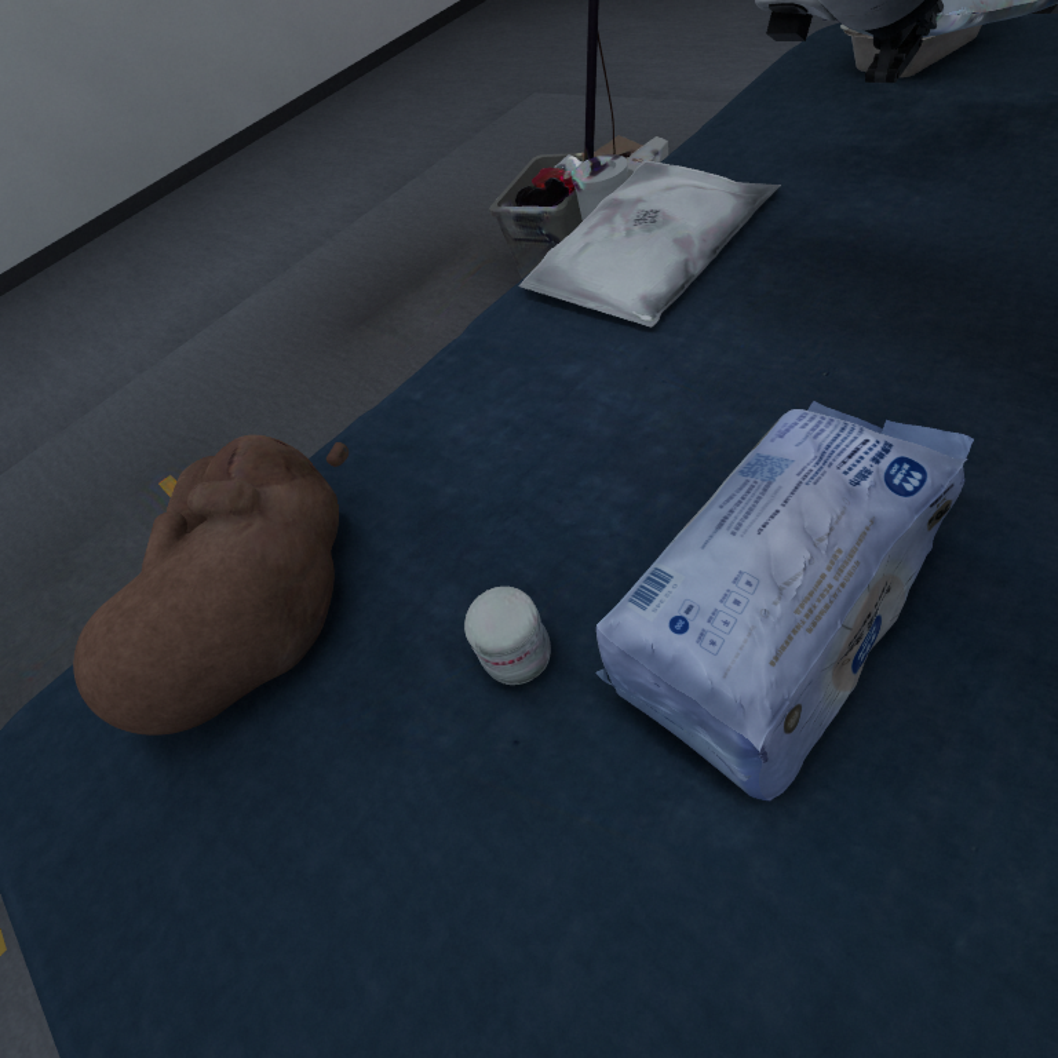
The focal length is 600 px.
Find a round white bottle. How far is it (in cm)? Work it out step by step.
Pixel: (502, 672)
Edges: (486, 670), (550, 647)
Size in the image = √((550 - 486)² + (670 - 647)²) = 68 px
True size ≈ 4.8 cm
Depth = focal length × true size / size in the image = 600 × 4.8 / 68 = 42.4 cm
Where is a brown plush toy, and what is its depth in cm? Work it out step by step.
Pixel: (250, 561)
Edges: (136, 734), (309, 460)
Size in the image = √((309 - 136)² + (734 - 460)²) = 324 px
True size ≈ 23.5 cm
Depth = focal length × true size / size in the image = 600 × 23.5 / 324 = 43.5 cm
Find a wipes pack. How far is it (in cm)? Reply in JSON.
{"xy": [795, 555], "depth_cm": 32.0}
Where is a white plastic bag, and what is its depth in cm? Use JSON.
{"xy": [619, 267], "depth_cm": 65.0}
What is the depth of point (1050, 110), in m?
0.687
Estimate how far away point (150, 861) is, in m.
0.410
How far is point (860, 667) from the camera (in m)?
0.365
